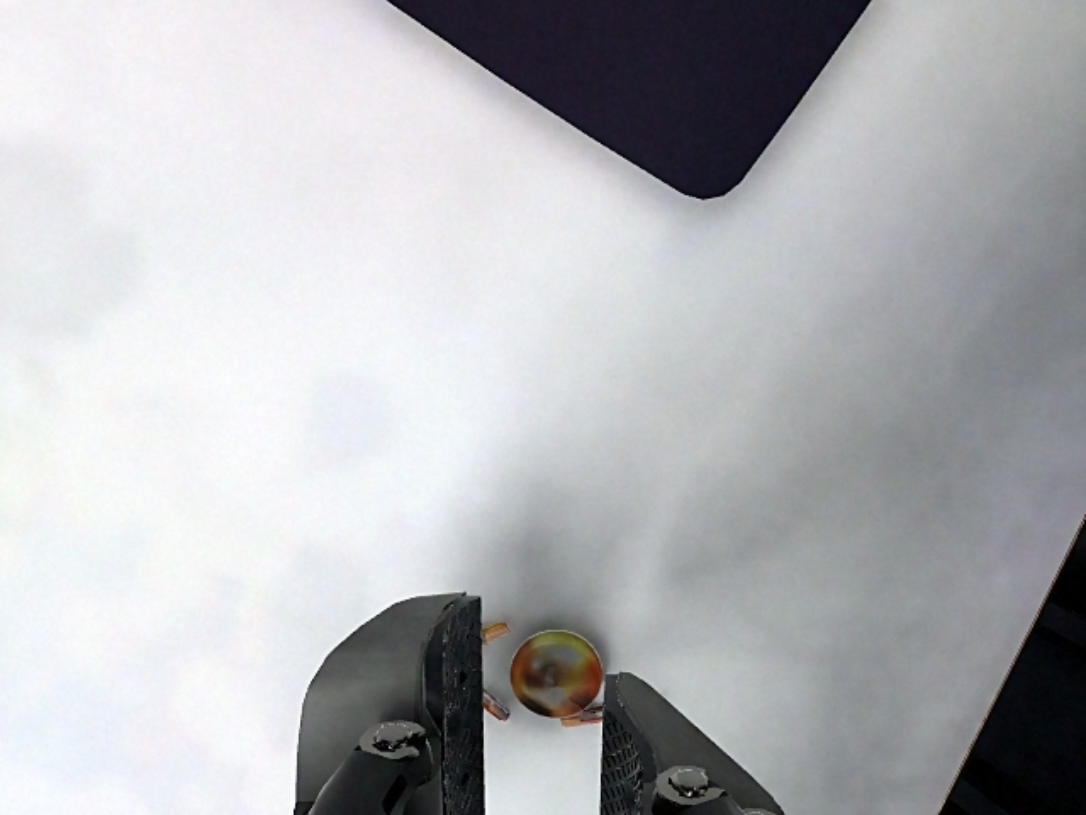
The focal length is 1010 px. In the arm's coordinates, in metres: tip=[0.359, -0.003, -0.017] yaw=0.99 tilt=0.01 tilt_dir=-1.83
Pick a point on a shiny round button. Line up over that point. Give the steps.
Shiny round button: at (537, 678)
Where the gripper would land: (543, 644)
Error right in the picture ≈ -0.001 m
Error up in the picture ≈ -0.006 m
Picture right, in the arm's axes = (cos(yaw), sin(yaw)) = (cos(0.99), sin(0.99)) = (0.549, 0.836)
Picture up, in the arm's axes = (-sin(yaw), cos(yaw)) = (-0.836, 0.549)
Move = error right × picture right + error up × picture up = -0.001 × (0.549, 0.836) + (-0.006) × (-0.836, 0.549) = (0.004, -0.004) m
Target = tip + move = (0.359, -0.003) + (0.004, -0.004) = (0.363, -0.007) m
Distance to move = √(0.004² + (-0.004)²) = 0.006 m
Lined up before moving (within 0.02 m)? 0.006 < 0.02, so yes
